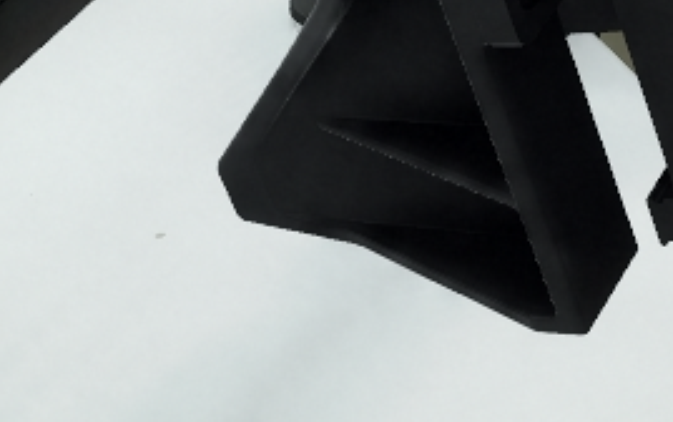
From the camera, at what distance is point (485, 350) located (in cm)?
69.8

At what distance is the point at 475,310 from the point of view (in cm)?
70.9

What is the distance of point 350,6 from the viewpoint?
1.121 feet

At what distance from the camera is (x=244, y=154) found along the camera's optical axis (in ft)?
1.248

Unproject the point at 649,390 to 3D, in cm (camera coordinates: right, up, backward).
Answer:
(9.4, -5.4, -69.2)

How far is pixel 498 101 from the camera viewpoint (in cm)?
31.5

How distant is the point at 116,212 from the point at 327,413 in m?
0.101

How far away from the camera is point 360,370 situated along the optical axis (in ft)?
2.264

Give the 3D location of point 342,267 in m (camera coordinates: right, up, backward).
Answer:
(0.002, -0.018, -0.716)

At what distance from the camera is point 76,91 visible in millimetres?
759

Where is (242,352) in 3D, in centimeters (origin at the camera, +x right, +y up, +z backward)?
(-2.8, -4.3, -69.1)

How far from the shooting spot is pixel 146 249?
2.349 ft

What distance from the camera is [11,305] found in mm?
698

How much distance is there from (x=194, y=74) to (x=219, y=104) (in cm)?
1.6
